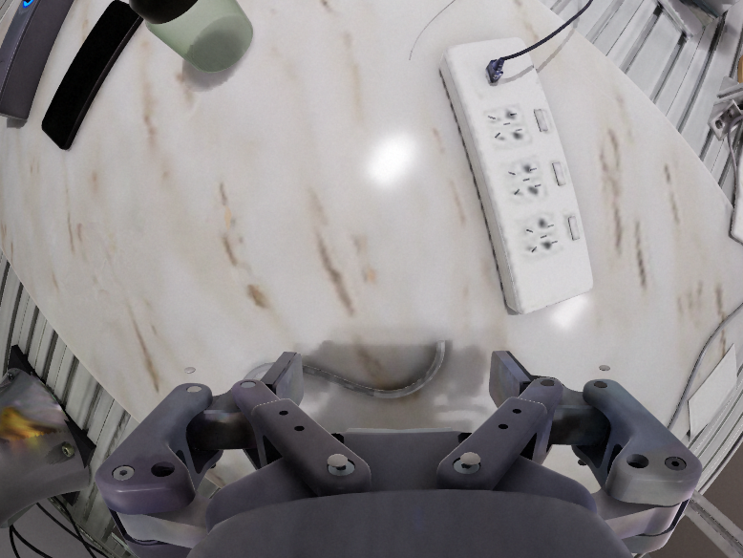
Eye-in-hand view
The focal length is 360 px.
**Question:** What lateral and vertical jog brings the TCP onto the line toward the surface at [338, 66]? [cm]
**Answer:** Left 4.6 centimeters; up 19.8 centimeters.

**Question:** Tell me if the tool tip is pointed at the white power strip at [524, 214] with no more than 5 centimeters of miss. (Y/N)
**Answer:** N.

**Question:** What move do the gripper fingers need, in their own frame, to reach the black smartphone at [77, 75]? [cm]
**Answer:** Left 34.5 centimeters; up 23.9 centimeters; forward 10.4 centimeters.

